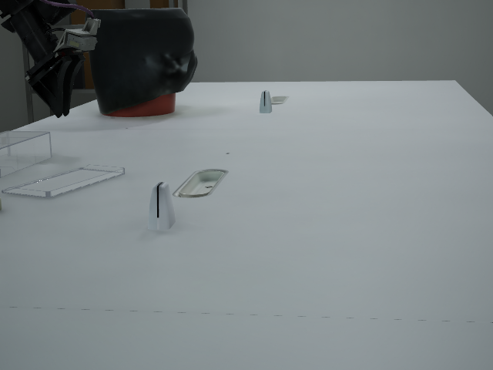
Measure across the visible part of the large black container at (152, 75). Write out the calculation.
True size ~ 29.5 cm
Edges: (142, 8), (144, 116)
Size in pixels = sqrt((144 - 142)**2 + (116 - 8)**2) = 108 px
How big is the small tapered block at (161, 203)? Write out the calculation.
True size ~ 6.7 cm
Edges: (161, 181), (161, 229)
Size in pixels = 229 - 181 = 48 px
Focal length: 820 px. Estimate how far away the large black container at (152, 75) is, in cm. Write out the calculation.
Depth = focal length * true size / size in pixels = 820 * 29.5 / 108 = 224.0 cm
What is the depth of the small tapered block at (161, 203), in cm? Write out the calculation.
Depth = focal length * true size / size in pixels = 820 * 6.7 / 48 = 114.5 cm
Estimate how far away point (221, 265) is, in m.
0.968
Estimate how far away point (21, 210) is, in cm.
125.0
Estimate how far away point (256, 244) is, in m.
1.048
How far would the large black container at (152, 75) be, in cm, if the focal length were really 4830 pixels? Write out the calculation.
Depth = focal length * true size / size in pixels = 4830 * 29.5 / 108 = 1319.3 cm
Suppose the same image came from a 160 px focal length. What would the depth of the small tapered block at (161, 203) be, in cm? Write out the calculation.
Depth = focal length * true size / size in pixels = 160 * 6.7 / 48 = 22.3 cm
